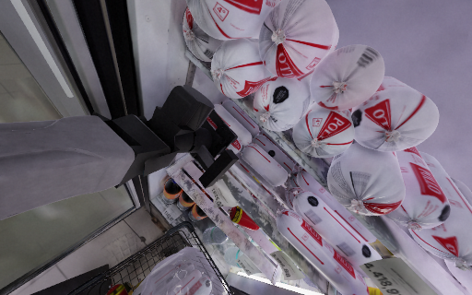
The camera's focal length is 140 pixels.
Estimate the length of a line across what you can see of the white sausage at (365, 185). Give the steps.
Real span ≈ 8.0 cm
Endpoints: (357, 213), (376, 150)
Apparent span = √((376 - 357)² + (213 - 150)²) = 66 px
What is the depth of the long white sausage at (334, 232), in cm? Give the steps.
Real span ≈ 6.8 cm
Endpoints: (326, 241), (344, 222)
Apparent span = √((344 - 326)² + (241 - 222)²) = 26 px
Depth = focal length · real span / apparent span = 140 · 6.8 / 26 = 36.6 cm
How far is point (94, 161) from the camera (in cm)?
11.5
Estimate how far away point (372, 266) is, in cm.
21.9
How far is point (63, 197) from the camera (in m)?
0.116
